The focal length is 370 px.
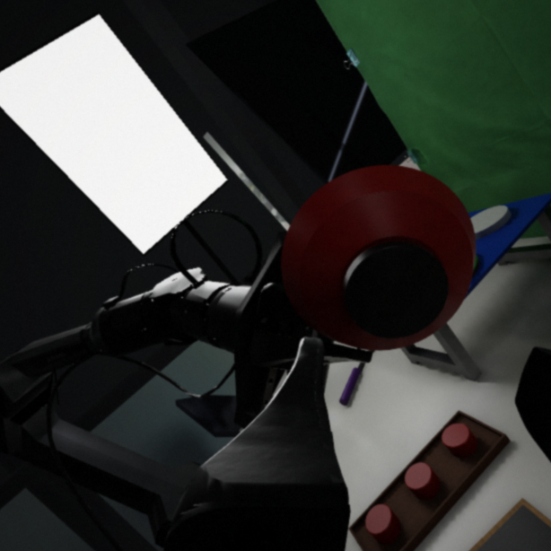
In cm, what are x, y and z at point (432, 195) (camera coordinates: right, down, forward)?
(7.4, -3.8, 17.4)

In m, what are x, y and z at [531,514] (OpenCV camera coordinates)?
(0.238, 0.222, 0.344)

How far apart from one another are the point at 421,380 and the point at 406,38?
618 millimetres

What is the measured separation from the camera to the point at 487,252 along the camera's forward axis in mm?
566

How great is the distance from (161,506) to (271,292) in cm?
34.7

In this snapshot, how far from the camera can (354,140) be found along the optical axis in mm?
1093

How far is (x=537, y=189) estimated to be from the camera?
686 millimetres

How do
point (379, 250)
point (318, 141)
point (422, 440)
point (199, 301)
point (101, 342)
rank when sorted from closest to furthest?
point (379, 250) → point (199, 301) → point (101, 342) → point (422, 440) → point (318, 141)

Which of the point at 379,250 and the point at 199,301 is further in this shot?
the point at 199,301

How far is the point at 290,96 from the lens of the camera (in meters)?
1.082

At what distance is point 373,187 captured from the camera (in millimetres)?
174

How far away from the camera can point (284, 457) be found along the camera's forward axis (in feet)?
0.194

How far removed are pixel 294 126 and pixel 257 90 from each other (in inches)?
5.88

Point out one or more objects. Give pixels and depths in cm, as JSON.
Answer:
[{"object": "red cylinder", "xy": [424, 481], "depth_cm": 43.2}, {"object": "blue table", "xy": [493, 230], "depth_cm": 60.6}, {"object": "red bowl", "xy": [412, 258], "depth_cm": 16.1}]

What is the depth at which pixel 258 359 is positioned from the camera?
240mm

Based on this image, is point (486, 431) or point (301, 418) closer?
point (301, 418)

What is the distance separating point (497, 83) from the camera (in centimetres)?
61.3

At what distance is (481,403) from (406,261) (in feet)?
1.457
